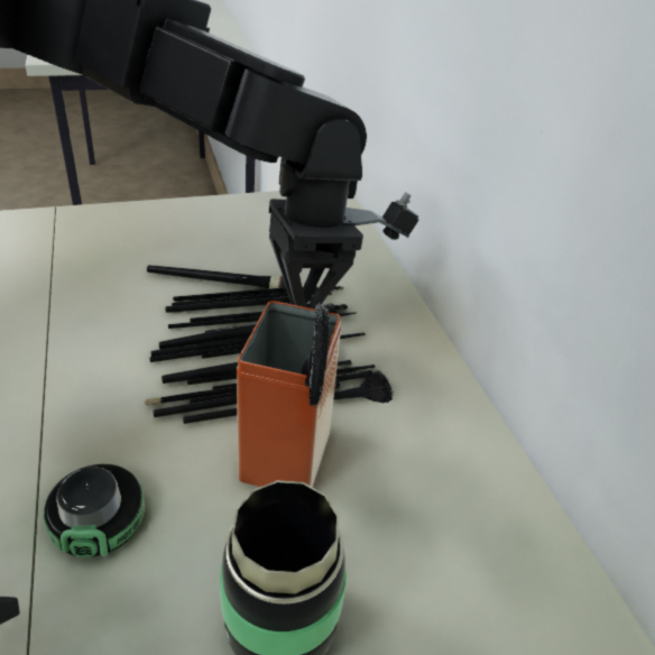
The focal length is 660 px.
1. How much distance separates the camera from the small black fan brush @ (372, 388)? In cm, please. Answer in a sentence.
The range from the camera to the small black fan brush @ (372, 388) is 67.7 cm.
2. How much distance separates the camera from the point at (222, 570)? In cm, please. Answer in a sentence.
The range from the camera to the point at (222, 570) is 42.6 cm.
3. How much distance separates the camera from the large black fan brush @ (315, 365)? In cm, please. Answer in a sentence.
The range from the camera to the large black fan brush @ (315, 365) is 45.3 cm.
